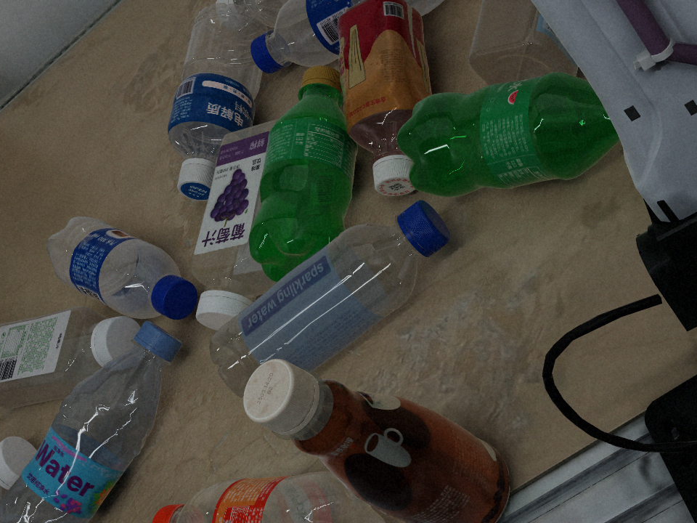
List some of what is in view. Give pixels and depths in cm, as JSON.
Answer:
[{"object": "brown plastic bottle", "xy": [450, 468], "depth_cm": 52.2}, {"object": "clear plastic bottle", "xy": [367, 261], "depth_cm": 63.1}]

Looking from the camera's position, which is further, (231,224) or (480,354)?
(231,224)

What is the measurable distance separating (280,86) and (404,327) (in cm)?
28.3

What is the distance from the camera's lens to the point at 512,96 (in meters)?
0.601

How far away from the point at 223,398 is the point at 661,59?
1.564 ft

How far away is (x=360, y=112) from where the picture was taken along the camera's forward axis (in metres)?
0.698

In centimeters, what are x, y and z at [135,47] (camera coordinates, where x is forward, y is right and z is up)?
(104.1, -20.7, 20.7)

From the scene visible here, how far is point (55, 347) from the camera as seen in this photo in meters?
0.823

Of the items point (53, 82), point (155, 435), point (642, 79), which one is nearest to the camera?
point (642, 79)

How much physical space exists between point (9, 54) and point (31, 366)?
53.1cm

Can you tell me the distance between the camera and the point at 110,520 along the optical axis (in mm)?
757

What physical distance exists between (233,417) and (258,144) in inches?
7.72

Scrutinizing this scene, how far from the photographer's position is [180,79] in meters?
0.962

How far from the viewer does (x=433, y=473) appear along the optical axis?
1.686 feet

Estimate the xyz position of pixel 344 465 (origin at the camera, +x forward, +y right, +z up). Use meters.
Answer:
(0.496, -0.002, -0.095)

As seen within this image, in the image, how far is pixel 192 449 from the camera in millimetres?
736

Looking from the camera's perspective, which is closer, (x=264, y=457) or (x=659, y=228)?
(x=659, y=228)

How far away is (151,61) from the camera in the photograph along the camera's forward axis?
1009 millimetres
